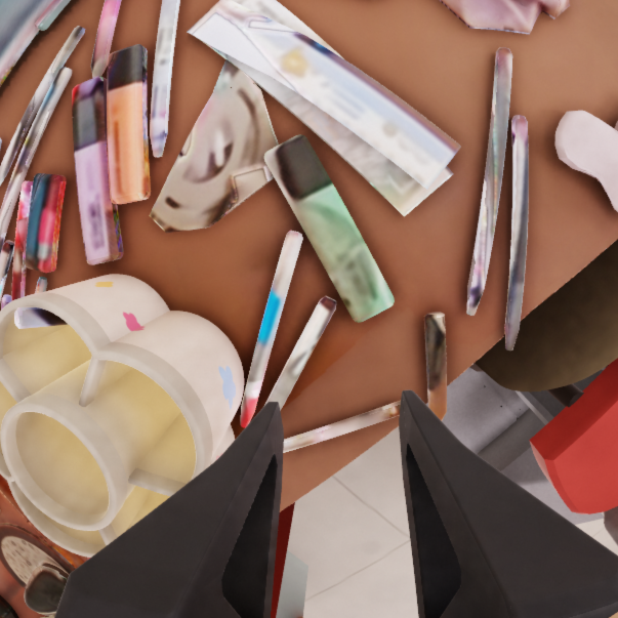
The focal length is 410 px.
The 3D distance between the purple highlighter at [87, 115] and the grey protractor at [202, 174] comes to 86 millimeters.
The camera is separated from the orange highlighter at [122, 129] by 201 millimeters.
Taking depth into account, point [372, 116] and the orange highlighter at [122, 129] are 140 millimeters apart.
